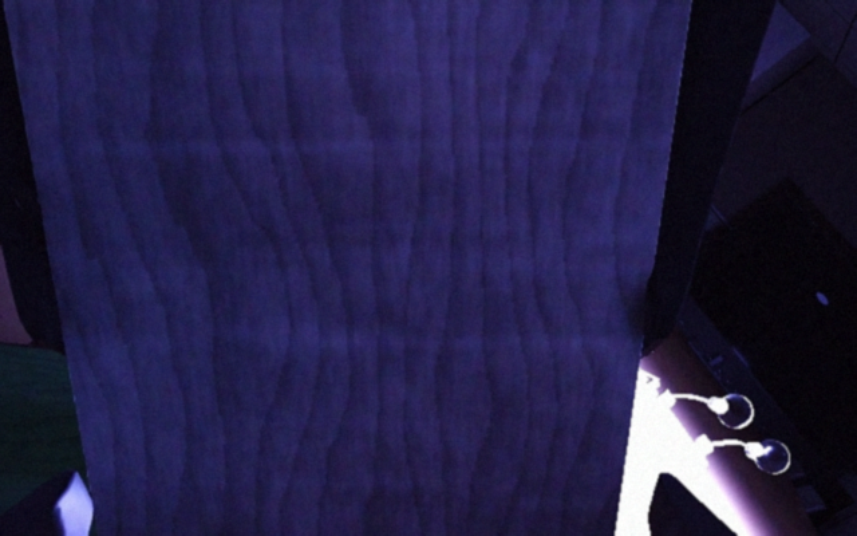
sensor-to-point [82, 471] distance:
22.8cm
point [4, 97] side relative to gripper (left/right):
Left
gripper lateral delta to point [15, 347]:
Left: 13.2cm
gripper lateral delta to point [82, 471]:
Left: 10.5cm
remaining gripper advance to point [4, 97]:
0.7cm
